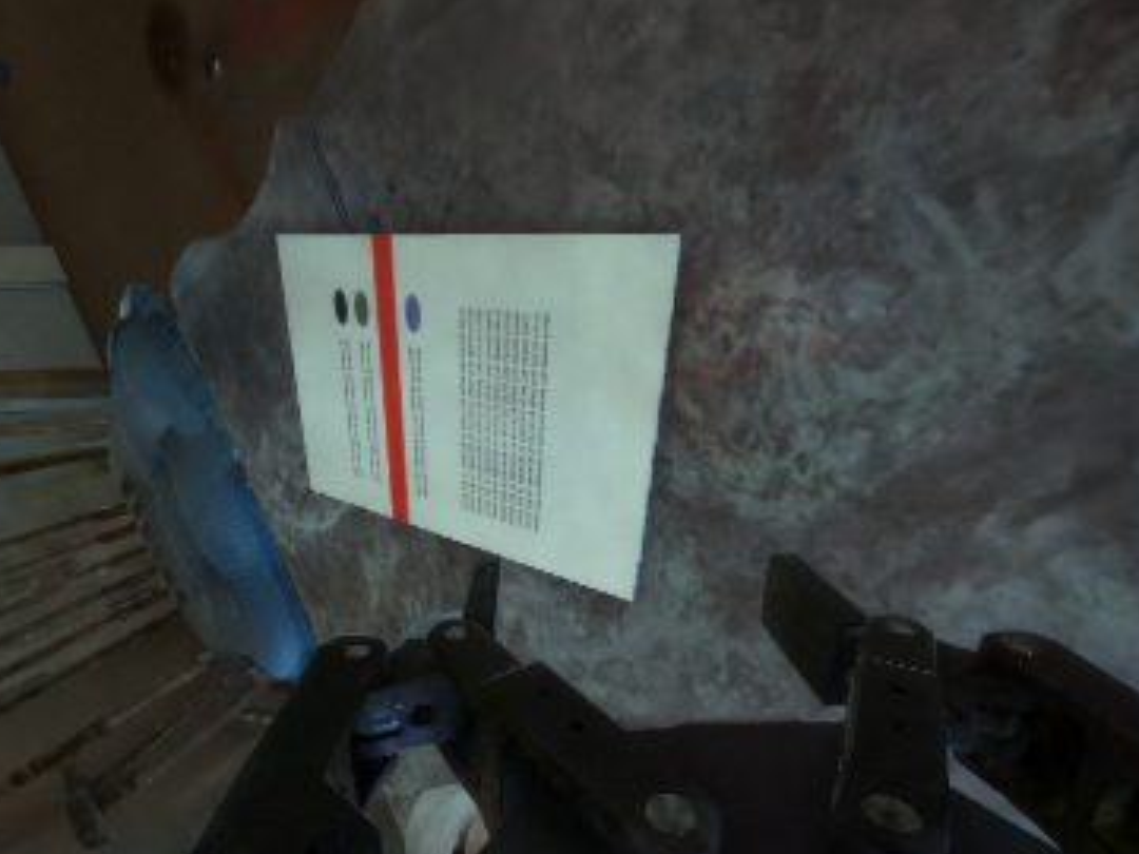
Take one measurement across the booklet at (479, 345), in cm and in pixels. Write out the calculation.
True size ≈ 15.1 cm
Opposite edges: (479, 234), (479, 547)
Size in pixels = 547 − 234 = 313 px
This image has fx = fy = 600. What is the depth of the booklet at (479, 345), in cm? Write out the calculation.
Depth = focal length × true size / size in pixels = 600 × 15.1 / 313 = 28.9 cm
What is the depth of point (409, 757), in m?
0.443
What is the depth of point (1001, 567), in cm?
19.2
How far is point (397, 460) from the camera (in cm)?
33.4
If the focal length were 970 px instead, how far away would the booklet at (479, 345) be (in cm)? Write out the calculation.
Depth = focal length × true size / size in pixels = 970 × 15.1 / 313 = 46.8 cm
